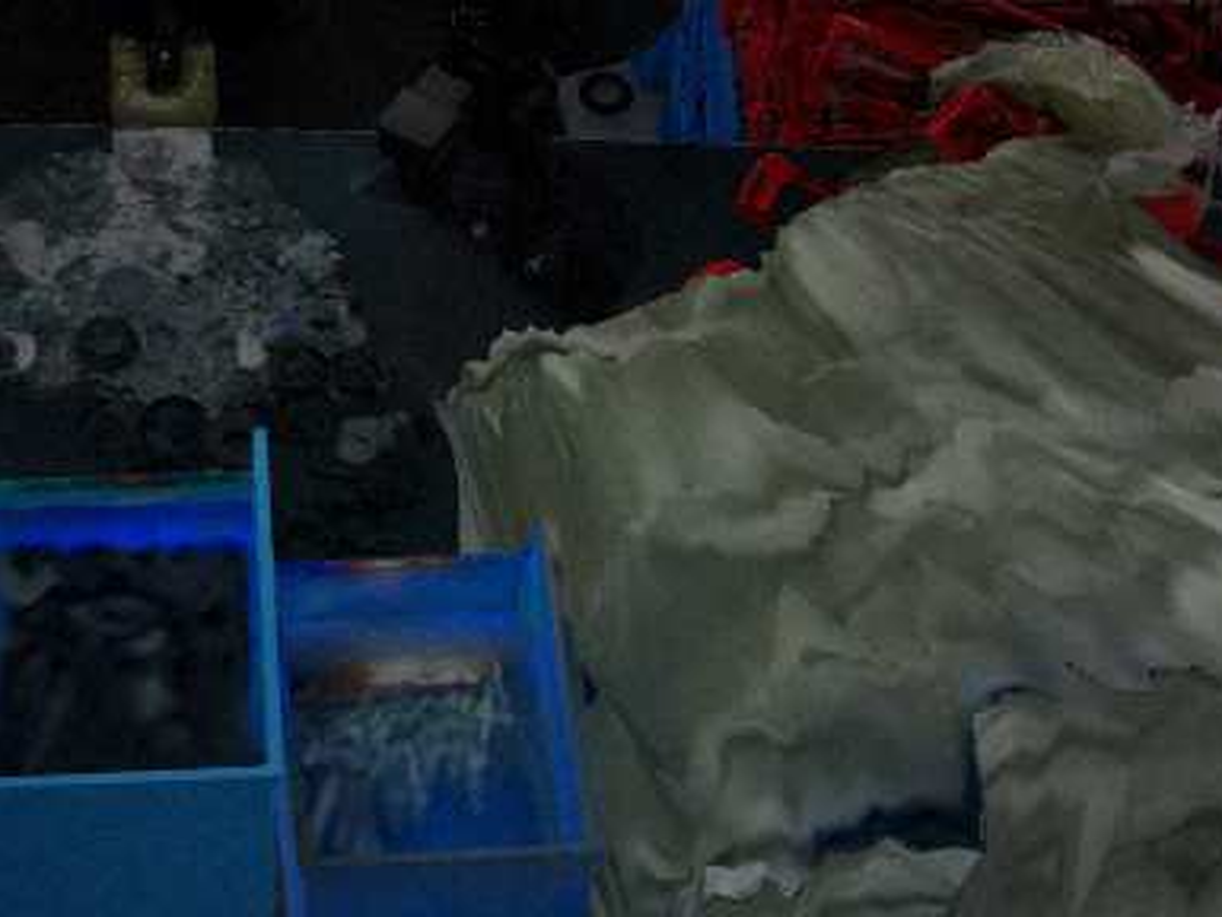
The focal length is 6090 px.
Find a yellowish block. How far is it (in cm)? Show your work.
Pixel: (141, 106)
Edge pixels: (112, 106), (215, 106)
Size in pixels = 215 - 112 = 103 px
True size ≈ 7.8 cm
Distance from the camera = focal length × true size / size in pixels = 6090 × 7.8 / 103 = 461.2 cm
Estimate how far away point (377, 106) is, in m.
5.047
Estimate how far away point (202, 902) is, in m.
3.807
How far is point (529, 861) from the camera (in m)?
3.839
